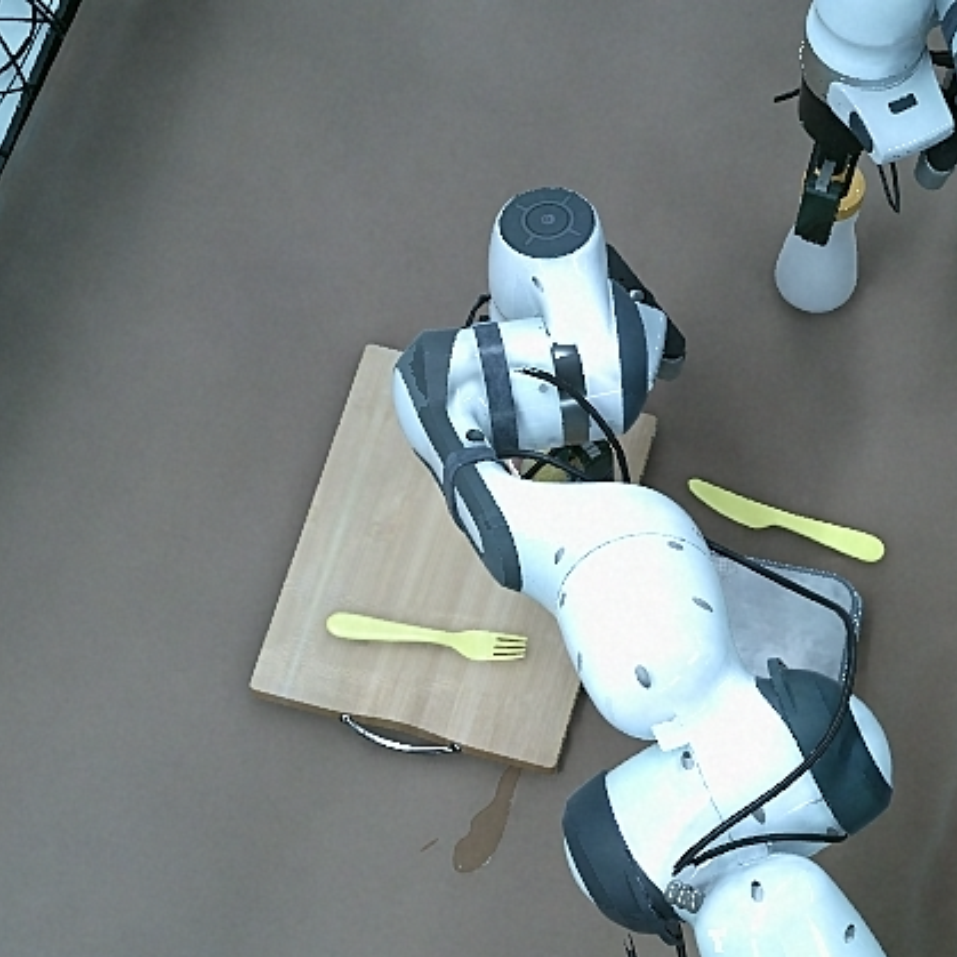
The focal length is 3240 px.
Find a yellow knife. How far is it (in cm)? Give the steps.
Position in the image: (716, 494)
Edges: (694, 494), (883, 554)
Apparent size = √((883 - 694)² + (554 - 494)²) = 198 px
Real size ≈ 16.5 cm
Distance = focal length · real size / apparent size = 3240 · 16.5 / 198 = 270.0 cm
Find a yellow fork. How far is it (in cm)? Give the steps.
Position in the image: (343, 622)
Edges: (326, 623), (522, 651)
Apparent size = √((522 - 326)² + (651 - 623)²) = 198 px
Real size ≈ 16.1 cm
Distance = focal length · real size / apparent size = 3240 · 16.1 / 198 = 263.5 cm
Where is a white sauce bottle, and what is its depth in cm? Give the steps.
Position in the image: (805, 268)
Edges: (779, 259), (856, 262)
Apparent size = √((856 - 779)² + (262 - 259)²) = 77 px
Real size ≈ 6.6 cm
Distance = focal length · real size / apparent size = 3240 · 6.6 / 77 = 277.7 cm
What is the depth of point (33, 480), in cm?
271.7
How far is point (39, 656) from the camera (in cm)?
264.7
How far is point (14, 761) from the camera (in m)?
2.607
